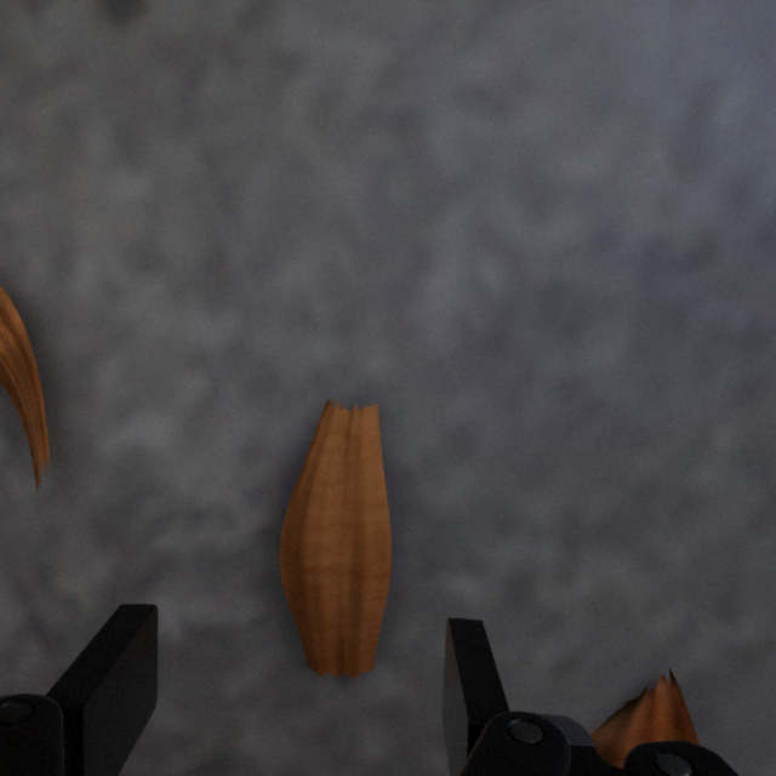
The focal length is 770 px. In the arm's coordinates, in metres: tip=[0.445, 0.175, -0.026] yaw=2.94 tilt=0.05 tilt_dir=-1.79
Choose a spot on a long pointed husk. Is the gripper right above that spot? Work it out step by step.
Long pointed husk: at (24, 392)
Going straight down, the gripper lands at: (320, 582)
Gap right in the image ≈ -0.077 m
Gap up in the image ≈ 0.044 m
Image right, in the arm's axes = (cos(yaw), sin(yaw)) = (cos(2.94), sin(2.94)) = (-0.980, 0.200)
Image up, in the arm's axes = (-sin(yaw), cos(yaw)) = (-0.200, -0.980)
Move = gap right * image right + gap up * image up = -0.077 * (-0.980, 0.200) + 0.044 * (-0.200, -0.980) = (0.067, -0.059) m
Target = tip + move = (0.445, 0.175) + (0.067, -0.059) = (0.512, 0.116) m
Distance to move = sqrt(0.067^2 + (-0.059)^2) = 0.089 m
Lined up (within 0.02 m)? 0.089 >= 0.02, so no
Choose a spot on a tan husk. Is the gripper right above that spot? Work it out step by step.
Tan husk: at (330, 517)
Going straight down, the gripper lands at: (320, 582)
Gap right in the image ≈ 0.002 m
Gap up in the image ≈ 0.017 m
Image right, in the arm's axes = (cos(yaw), sin(yaw)) = (cos(2.94), sin(2.94)) = (-0.980, 0.200)
Image up, in the arm's axes = (-sin(yaw), cos(yaw)) = (-0.200, -0.980)
Move = gap right * image right + gap up * image up = 0.002 * (-0.980, 0.200) + 0.017 * (-0.200, -0.980) = (-0.005, -0.016) m
Target = tip + move = (0.445, 0.175) + (-0.005, -0.016) = (0.440, 0.159) m
Distance to move = sqrt((-0.005)^2 + (-0.016)^2) = 0.017 m
Lined up (within 0.02 m)? 0.017 < 0.02, so yes
